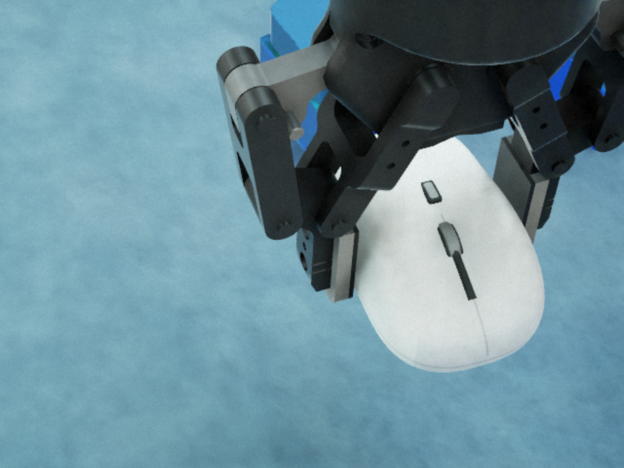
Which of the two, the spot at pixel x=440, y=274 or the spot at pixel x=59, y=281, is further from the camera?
The spot at pixel x=59, y=281.
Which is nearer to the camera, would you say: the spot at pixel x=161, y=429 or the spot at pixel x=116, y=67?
The spot at pixel x=161, y=429.
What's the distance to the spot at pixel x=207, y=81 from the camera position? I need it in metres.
About 0.665 meters.
